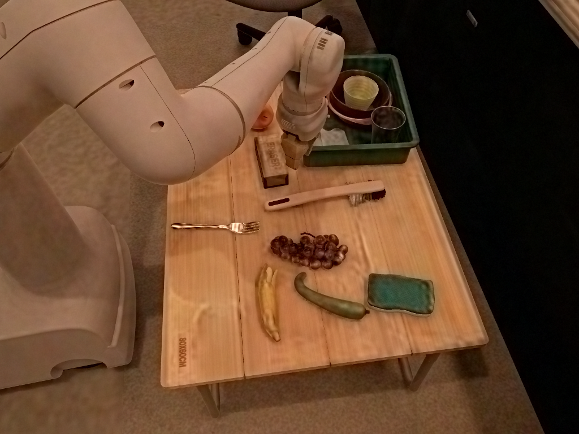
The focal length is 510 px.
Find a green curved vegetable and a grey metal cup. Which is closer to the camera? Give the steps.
Green curved vegetable: pixel (354, 311), depth ≈ 92.7 cm
Grey metal cup: pixel (384, 117), depth ≈ 118.1 cm
Comparison: 92.7 < 118.1
Closer to the camera: green curved vegetable
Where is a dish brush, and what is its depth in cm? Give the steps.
Location: (354, 190)
Opposite edges: (266, 201), (384, 190)
Span in pixels = √((384 − 266)² + (201 − 190)²) = 119 px
True span ≈ 26.0 cm
Distance = focal length × true span ÷ span in pixels = 510 × 26.0 ÷ 119 = 111.4 cm
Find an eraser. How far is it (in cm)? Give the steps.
Location: (277, 166)
Opposite edges: (258, 163), (284, 157)
Span in pixels = √((284 − 258)² + (163 − 157)²) = 27 px
True span ≈ 6.0 cm
Distance = focal length × true span ÷ span in pixels = 510 × 6.0 ÷ 27 = 113.3 cm
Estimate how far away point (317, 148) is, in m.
1.107
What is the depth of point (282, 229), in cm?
107.4
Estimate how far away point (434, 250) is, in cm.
104.0
